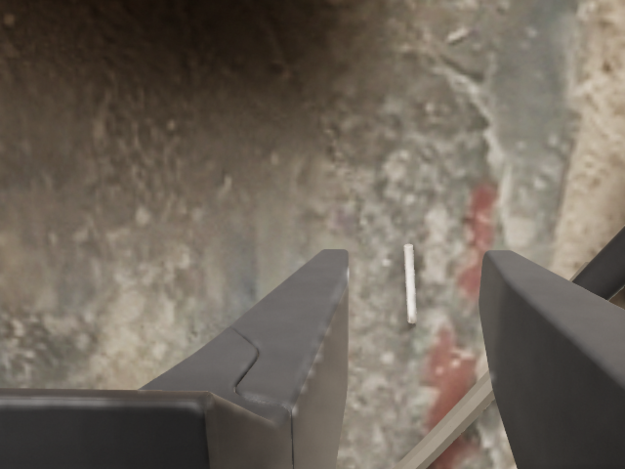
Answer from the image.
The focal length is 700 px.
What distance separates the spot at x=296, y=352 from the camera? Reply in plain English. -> It's 2.7 inches away.
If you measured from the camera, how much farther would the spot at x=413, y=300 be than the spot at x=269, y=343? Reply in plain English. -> About 5.8 inches further away.
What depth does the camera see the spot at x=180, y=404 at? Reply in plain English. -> I'd estimate 1.4 inches.
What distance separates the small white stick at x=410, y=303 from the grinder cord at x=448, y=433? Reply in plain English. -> Looks like 1.7 inches.
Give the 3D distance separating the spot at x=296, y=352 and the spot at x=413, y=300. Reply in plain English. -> My estimate is 6.1 inches.
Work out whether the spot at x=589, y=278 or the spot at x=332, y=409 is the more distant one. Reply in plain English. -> It would be the spot at x=589, y=278.
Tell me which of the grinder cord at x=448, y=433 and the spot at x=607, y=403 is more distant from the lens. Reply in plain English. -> That's the grinder cord at x=448, y=433.
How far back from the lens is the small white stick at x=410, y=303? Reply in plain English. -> 8.7 inches, roughly.
